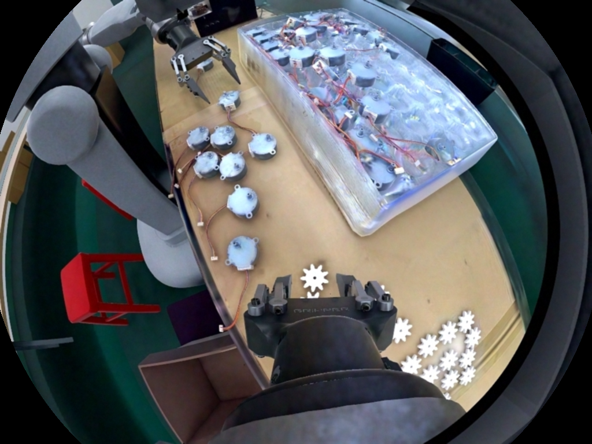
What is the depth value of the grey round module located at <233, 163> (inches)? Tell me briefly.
The grey round module located at <233, 163> appears at a camera distance of 10.8 inches.
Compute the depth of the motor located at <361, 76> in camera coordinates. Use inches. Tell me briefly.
The z-distance from the camera to the motor located at <361, 76> is 8.5 inches.
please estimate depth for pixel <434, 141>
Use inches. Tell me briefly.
From the viewpoint of this photo, pixel <434, 141> is 7.7 inches away.
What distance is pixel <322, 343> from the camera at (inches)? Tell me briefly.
Pixel <322, 343> has a depth from the camera of 2.6 inches.
